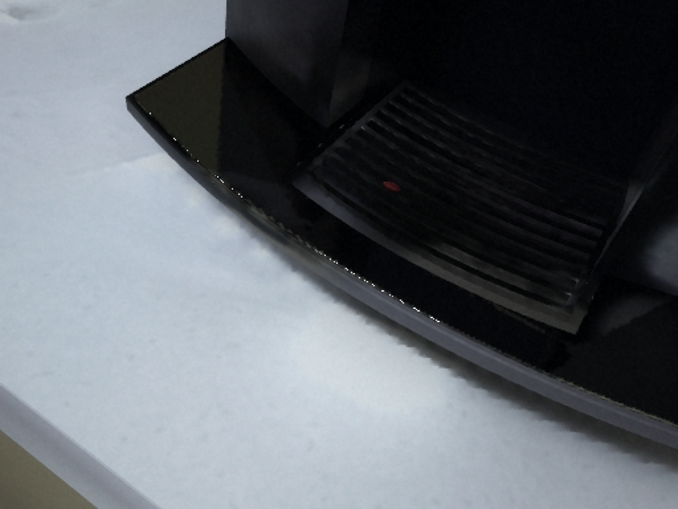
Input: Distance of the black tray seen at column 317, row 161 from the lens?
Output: 29.6 centimetres.
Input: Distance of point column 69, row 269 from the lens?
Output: 29.5 centimetres.
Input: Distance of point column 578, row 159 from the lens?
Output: 34.1 centimetres.
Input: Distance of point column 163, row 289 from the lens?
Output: 29.6 centimetres.
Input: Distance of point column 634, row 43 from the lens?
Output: 29.8 centimetres.
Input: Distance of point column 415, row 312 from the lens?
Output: 25.0 centimetres.
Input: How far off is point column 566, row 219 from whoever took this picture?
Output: 31.0 centimetres.
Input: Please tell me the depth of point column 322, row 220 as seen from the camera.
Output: 27.4 centimetres.
